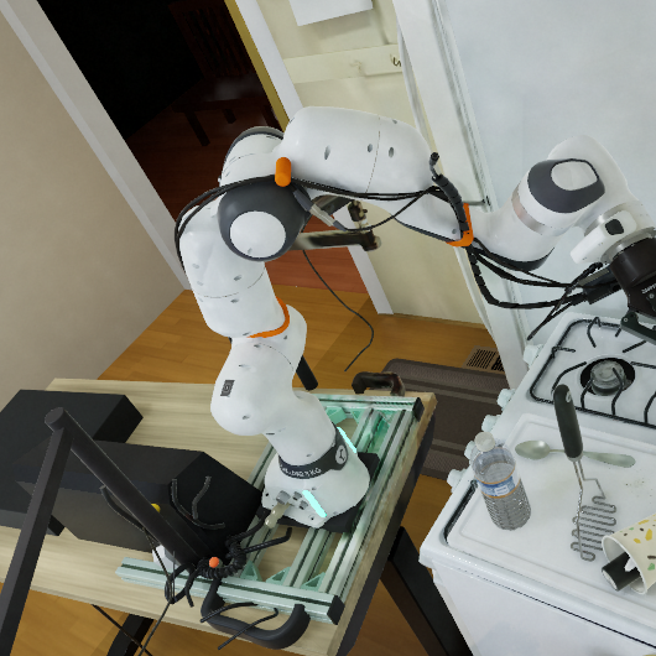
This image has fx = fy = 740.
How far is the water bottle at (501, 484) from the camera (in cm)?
111.9
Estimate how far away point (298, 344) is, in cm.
122.2
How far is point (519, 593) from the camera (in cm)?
116.1
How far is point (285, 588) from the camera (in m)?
1.321
